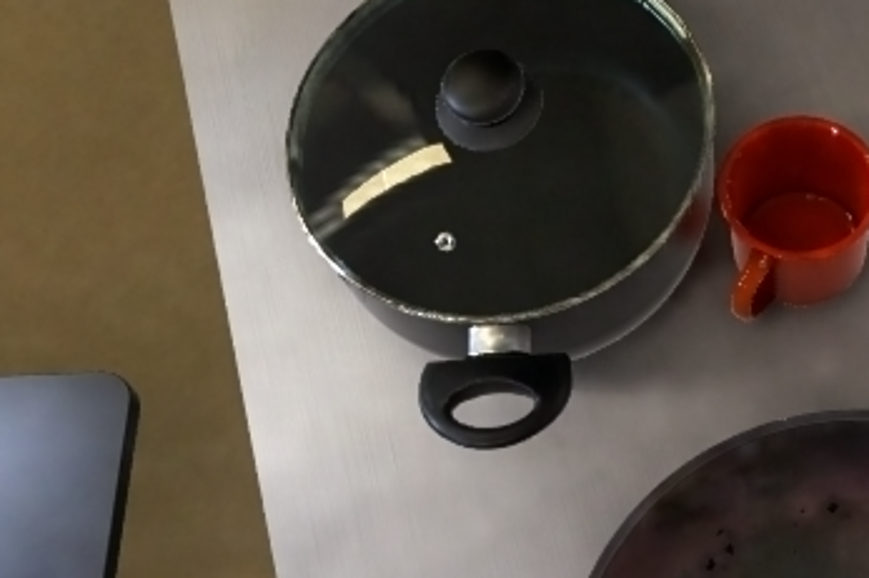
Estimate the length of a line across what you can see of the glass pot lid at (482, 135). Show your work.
True size ≈ 24.6 cm
Edge pixels: (286, 135), (713, 135)
Apparent size = 713 - 286 = 427 px
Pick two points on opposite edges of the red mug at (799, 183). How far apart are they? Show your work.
True size ≈ 11.3 cm
Edge pixels: (792, 115), (814, 304)
Apparent size = √((814 - 792)² + (304 - 115)²) = 190 px
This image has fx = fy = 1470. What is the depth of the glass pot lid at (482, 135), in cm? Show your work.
Depth = focal length × true size / apparent size = 1470 × 24.6 / 427 = 84.7 cm
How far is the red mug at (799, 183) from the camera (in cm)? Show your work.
Depth = focal length × true size / apparent size = 1470 × 11.3 / 190 = 87.4 cm
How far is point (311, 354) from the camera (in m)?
0.902
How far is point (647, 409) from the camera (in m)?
0.855
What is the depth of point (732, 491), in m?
0.801
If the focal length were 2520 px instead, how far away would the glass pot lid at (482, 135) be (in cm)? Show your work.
Depth = focal length × true size / apparent size = 2520 × 24.6 / 427 = 145.2 cm
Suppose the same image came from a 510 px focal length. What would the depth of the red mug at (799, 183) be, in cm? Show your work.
Depth = focal length × true size / apparent size = 510 × 11.3 / 190 = 30.3 cm
